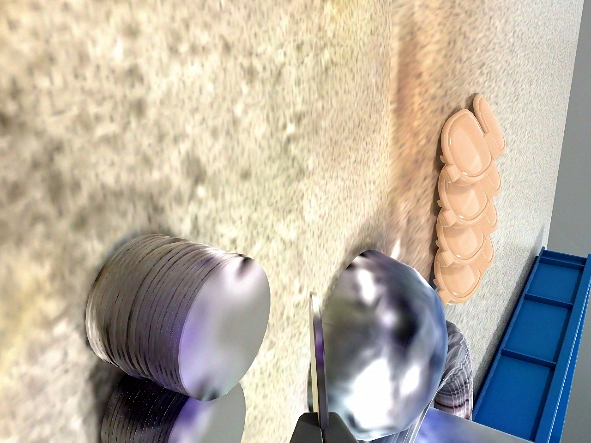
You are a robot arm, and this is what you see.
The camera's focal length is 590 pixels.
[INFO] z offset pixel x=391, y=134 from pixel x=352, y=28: 0.06 meters
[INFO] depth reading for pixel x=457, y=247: 0.43 meters
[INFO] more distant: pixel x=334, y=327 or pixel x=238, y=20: Pixel x=334, y=327
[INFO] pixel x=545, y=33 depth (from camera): 0.68 meters
